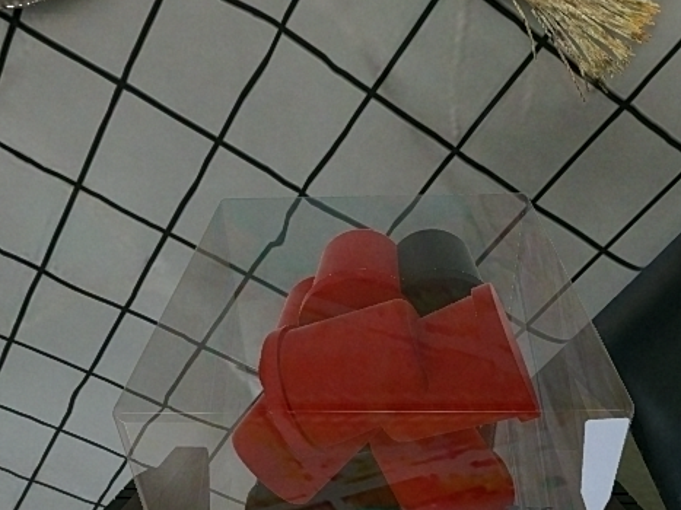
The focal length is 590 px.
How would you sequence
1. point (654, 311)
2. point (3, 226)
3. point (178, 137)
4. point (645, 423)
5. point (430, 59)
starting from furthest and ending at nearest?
point (654, 311)
point (645, 423)
point (3, 226)
point (178, 137)
point (430, 59)

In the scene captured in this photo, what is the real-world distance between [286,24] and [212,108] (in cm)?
4.1

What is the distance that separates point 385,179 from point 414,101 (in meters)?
0.032

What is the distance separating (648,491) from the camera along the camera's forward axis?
1391 mm

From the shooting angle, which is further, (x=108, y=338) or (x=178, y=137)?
(x=108, y=338)

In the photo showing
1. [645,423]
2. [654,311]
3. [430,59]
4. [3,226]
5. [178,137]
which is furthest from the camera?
[654,311]

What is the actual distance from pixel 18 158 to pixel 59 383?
0.120 metres

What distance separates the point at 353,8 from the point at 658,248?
0.158 m

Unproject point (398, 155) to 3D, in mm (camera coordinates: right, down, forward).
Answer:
(22, -38, 224)

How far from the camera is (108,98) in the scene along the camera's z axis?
21.9cm

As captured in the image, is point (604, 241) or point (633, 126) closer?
point (633, 126)

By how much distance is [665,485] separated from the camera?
1.081ft

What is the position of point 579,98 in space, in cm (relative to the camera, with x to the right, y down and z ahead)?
(8.4, -5.5, 20.6)

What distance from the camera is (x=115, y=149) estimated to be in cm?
22.9

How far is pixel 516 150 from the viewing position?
0.718ft

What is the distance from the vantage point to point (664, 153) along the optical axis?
0.704ft

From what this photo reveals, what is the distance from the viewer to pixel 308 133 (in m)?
0.222

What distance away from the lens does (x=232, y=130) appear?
223mm

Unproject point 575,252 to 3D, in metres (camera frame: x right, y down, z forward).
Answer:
(0.096, -0.001, 0.239)

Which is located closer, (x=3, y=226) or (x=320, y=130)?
(x=320, y=130)

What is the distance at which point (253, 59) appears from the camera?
20.9 cm

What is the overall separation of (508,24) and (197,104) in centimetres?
11.2

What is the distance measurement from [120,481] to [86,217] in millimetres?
167
